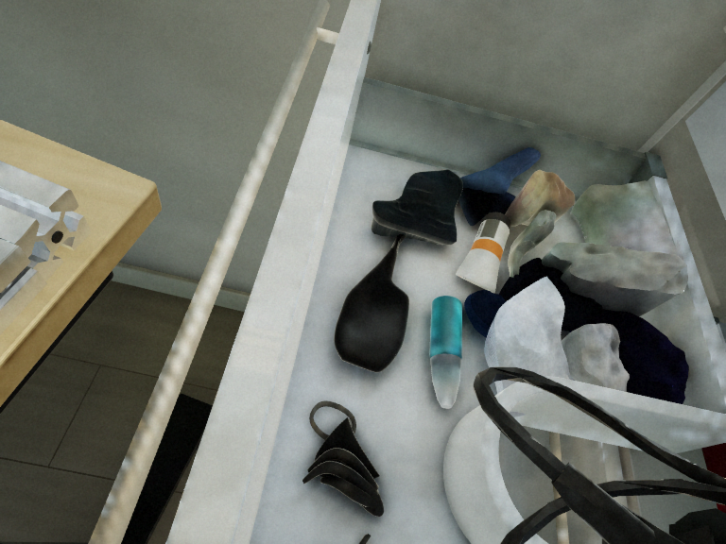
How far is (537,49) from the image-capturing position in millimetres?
442

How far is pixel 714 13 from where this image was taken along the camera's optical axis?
0.39 meters

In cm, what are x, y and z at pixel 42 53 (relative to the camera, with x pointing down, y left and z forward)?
(-26.9, 39.5, 53.6)

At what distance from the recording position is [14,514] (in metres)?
0.74

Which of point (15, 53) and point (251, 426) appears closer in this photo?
point (251, 426)

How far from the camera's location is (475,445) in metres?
0.28

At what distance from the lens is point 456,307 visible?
0.37 meters

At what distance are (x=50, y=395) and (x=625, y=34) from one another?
1.07 m

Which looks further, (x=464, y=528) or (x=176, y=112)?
(x=176, y=112)

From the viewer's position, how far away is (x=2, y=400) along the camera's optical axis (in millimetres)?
219

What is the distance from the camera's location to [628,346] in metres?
0.37

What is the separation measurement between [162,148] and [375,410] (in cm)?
51.6

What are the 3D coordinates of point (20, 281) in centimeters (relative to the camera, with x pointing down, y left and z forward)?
(0.5, 16.9, 21.5)

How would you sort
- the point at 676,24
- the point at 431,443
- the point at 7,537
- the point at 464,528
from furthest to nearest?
1. the point at 7,537
2. the point at 676,24
3. the point at 431,443
4. the point at 464,528

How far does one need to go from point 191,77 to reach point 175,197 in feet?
0.82

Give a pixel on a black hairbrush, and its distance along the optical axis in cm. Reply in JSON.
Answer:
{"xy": [377, 319], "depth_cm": 35.6}

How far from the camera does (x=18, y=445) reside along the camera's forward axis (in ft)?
2.61

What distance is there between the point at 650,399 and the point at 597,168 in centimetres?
28.0
